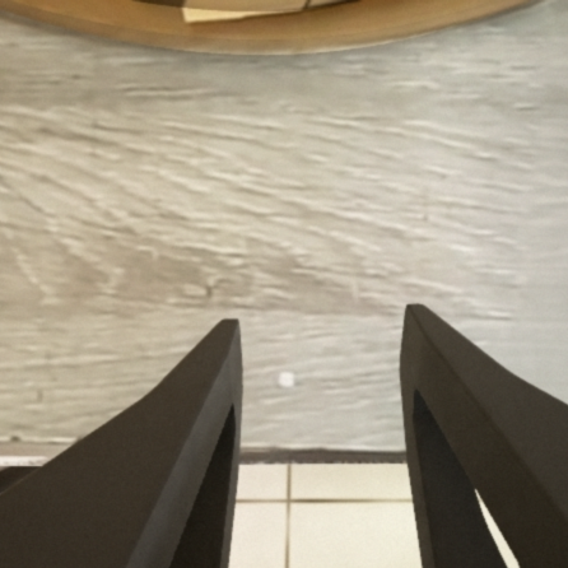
### Test item: indicate whether the surface at (371,116) is located left or right of the gripper.
right

### If the gripper were to line up with the surface at (117,125), would it shift left or right?
left

### How far is the surface at (371,116) beyond where the jaws currently end, along the gripper axis (cm)?
~10.8 cm

### How far ahead of your fingertips is the surface at (117,125), counting only the way the gripper faces (cm)?
~10.6 cm

